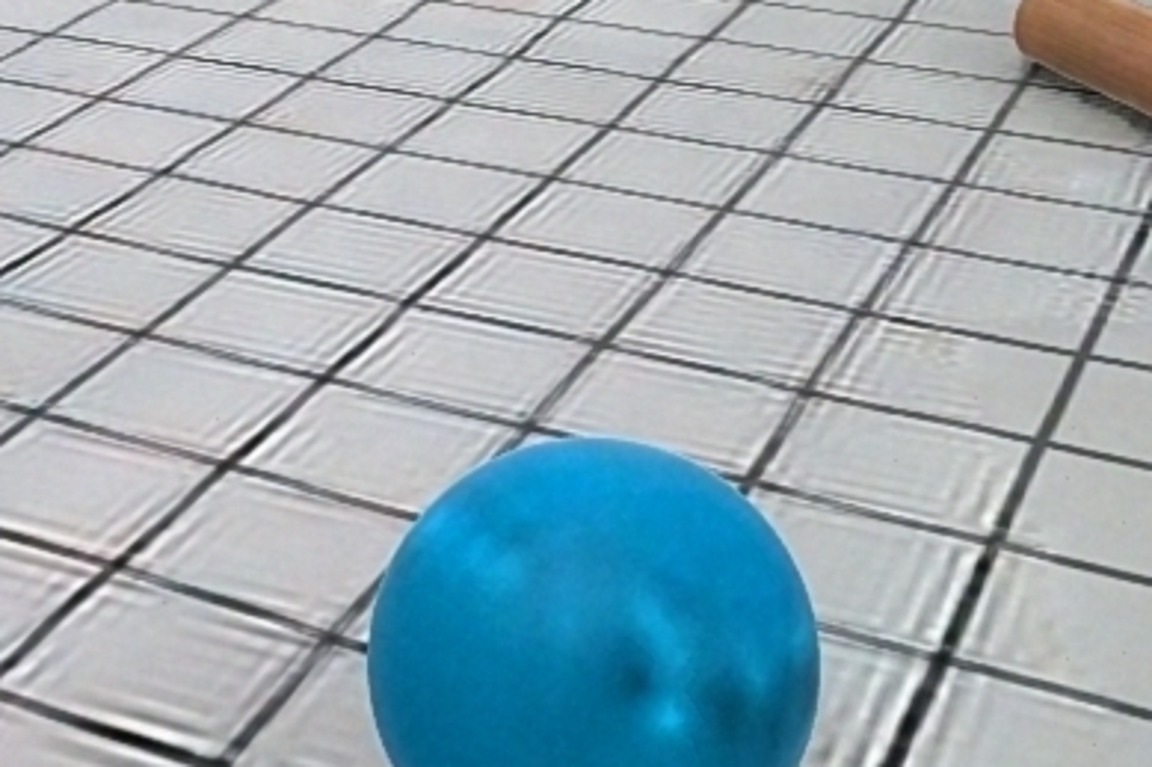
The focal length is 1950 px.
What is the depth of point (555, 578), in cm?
24.8
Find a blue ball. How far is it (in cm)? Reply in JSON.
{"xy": [531, 617], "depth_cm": 24.7}
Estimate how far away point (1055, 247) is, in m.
0.46
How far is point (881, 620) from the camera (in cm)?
33.4
